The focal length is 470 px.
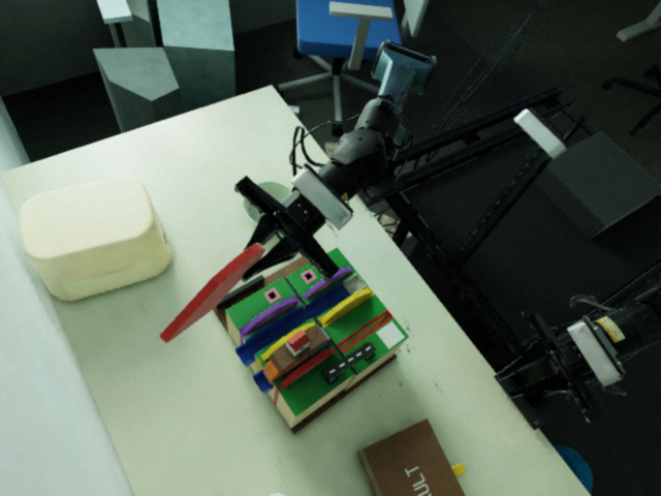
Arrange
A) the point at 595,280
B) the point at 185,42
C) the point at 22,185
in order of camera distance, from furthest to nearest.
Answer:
1. the point at 185,42
2. the point at 595,280
3. the point at 22,185

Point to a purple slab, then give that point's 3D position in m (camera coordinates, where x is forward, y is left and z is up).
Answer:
[278,307], at (0.825, 0.092, -0.105)

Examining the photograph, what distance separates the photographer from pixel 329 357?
2.700 feet

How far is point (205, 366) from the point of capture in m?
0.912

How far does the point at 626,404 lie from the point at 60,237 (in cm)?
199.4

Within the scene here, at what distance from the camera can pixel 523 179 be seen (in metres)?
0.826

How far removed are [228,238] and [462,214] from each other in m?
0.592

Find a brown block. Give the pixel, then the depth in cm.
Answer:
(288, 359), 76.3 cm

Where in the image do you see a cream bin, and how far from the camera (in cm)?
(72,264), 85.0 cm

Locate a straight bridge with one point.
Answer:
(367, 347)

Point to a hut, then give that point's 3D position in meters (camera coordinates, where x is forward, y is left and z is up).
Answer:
(302, 342), at (0.750, 0.046, -0.152)

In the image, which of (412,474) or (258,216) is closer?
(412,474)

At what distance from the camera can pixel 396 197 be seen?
3.977 ft

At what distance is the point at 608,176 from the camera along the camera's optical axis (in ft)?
4.104

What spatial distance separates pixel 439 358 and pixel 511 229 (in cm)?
42.2

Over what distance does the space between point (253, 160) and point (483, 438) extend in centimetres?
81.9

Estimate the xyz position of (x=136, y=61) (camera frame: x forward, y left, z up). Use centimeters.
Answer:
(153.0, 63.6, 61.2)

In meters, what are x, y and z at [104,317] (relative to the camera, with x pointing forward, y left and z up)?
(0.930, 0.450, -0.139)

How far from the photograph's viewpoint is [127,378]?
2.887ft

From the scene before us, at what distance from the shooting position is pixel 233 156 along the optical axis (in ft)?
3.864

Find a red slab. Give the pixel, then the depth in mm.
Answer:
(241, 261), 467 mm

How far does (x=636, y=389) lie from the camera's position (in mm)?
1842

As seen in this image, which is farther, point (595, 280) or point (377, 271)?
point (595, 280)
